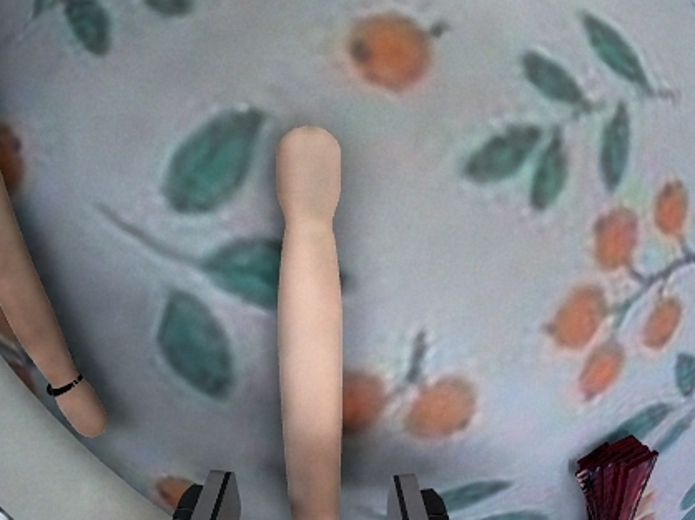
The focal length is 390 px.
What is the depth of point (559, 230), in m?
0.10
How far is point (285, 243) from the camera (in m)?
0.09
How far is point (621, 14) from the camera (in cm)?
8.8
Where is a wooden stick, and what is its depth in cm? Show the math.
Location: (303, 268)
Edge pixels: (277, 337), (342, 337)
Apparent span = 342 - 277 = 65 px
Physical span ~ 1.5 cm
Depth = focal length * physical span / apparent span = 390 * 1.5 / 65 = 9.0 cm
